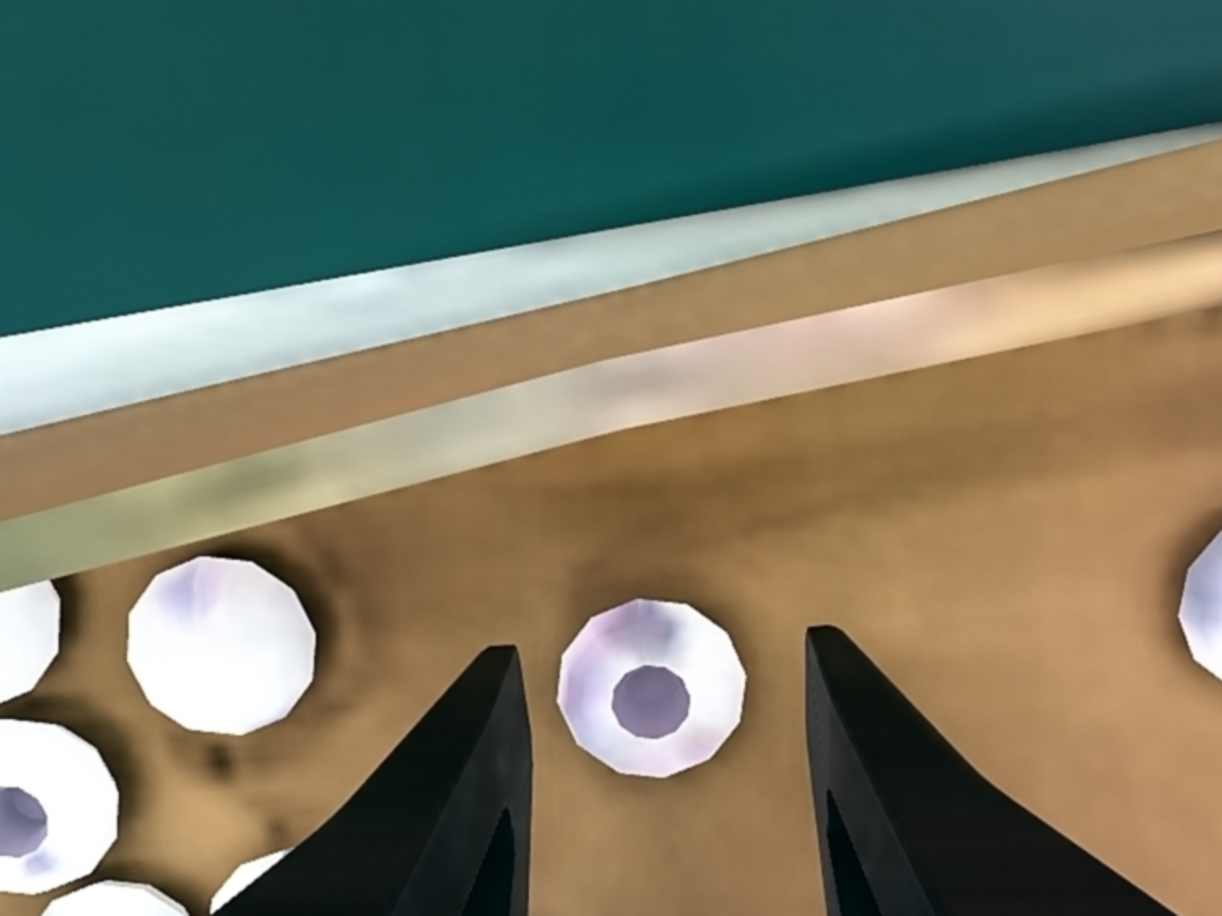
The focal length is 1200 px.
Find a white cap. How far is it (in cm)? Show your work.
Location: (249, 622)
Endpoints: (128, 636), (313, 655)
Size in the image = sqrt((313 - 128)^2 + (655 - 636)^2) = 186 px
Actual size ≈ 1.8 cm
Depth = focal length * actual size / size in the image = 1200 * 1.8 / 186 = 11.6 cm
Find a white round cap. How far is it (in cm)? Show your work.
Location: (654, 708)
Endpoints: (579, 634), (723, 741)
Size in the image = sqrt((723 - 579)^2 + (741 - 634)^2) = 179 px
Actual size ≈ 1.8 cm
Depth = focal length * actual size / size in the image = 1200 * 1.8 / 179 = 12.1 cm
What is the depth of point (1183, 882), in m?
0.132
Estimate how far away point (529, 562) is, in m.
0.126
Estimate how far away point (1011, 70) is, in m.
0.128
